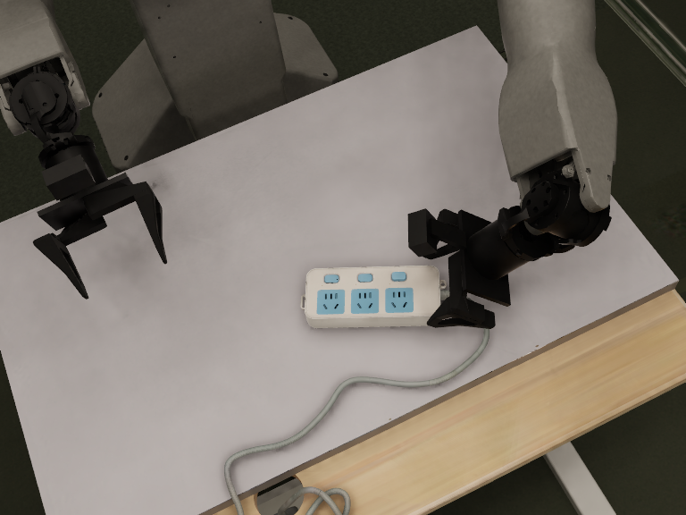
Question: Looking at this photo, what's the depth of the point at (75, 34)?
Answer: 2.29 m

Question: how far between the white power strip seen at (407, 296) and the point at (614, 423)
Answer: 0.80 m

Question: I'd like the distance from the camera to the white power strip seen at (407, 296).
Answer: 1.01 m

Question: how far away is the point at (679, 12) from the point at (623, 308)
Answer: 1.41 m

Question: Does the camera see the point at (614, 423) at a greater distance than the point at (623, 308)?
Answer: yes

